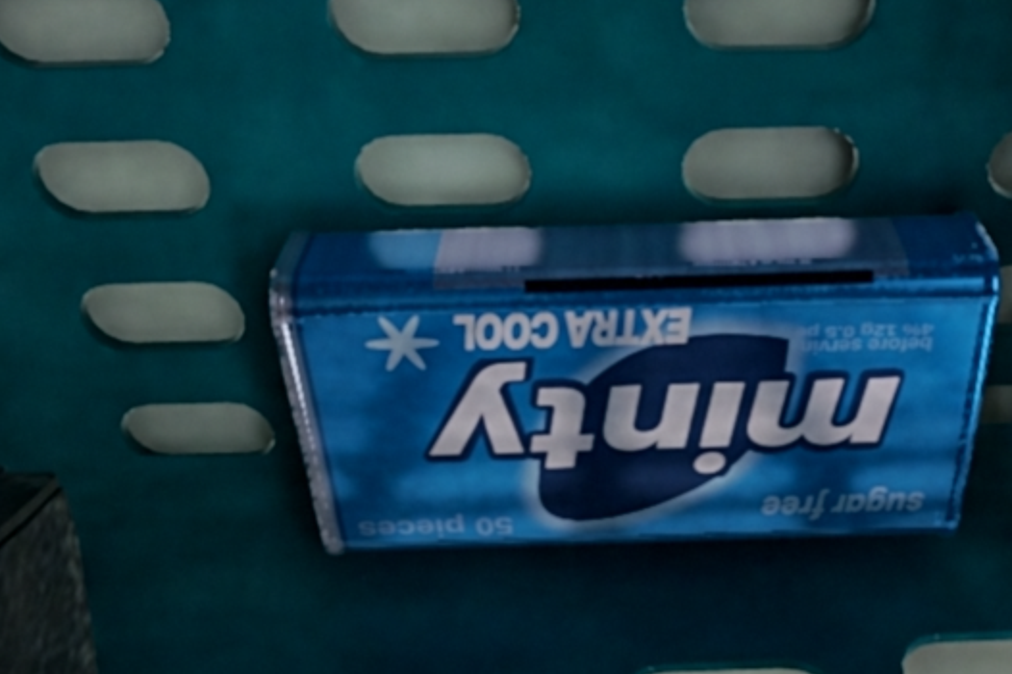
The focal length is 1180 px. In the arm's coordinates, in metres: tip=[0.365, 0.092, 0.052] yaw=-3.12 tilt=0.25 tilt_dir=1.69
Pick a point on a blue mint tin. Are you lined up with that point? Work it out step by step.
Blue mint tin: at (620, 420)
Going straight down, the gripper lands at: (668, 312)
Offset right in the image ≈ -0.005 m
Offset up in the image ≈ -0.014 m
Image right, in the arm's axes = (cos(yaw), sin(yaw)) = (cos(-3.12), sin(-3.12)) = (-1.000, -0.022)
Image up, in the arm's axes = (-sin(yaw), cos(yaw)) = (0.022, -1.000)
Move = offset right × image right + offset up × image up = -0.005 × (-1.000, -0.022) + (-0.014) × (0.022, -1.000) = (0.005, 0.014) m
Target = tip + move = (0.365, 0.092) + (0.005, 0.014) = (0.370, 0.106) m
Distance to move = √(0.005² + 0.014²) = 0.015 m
Lined up (within 0.02 m)? 0.015 < 0.02, so yes
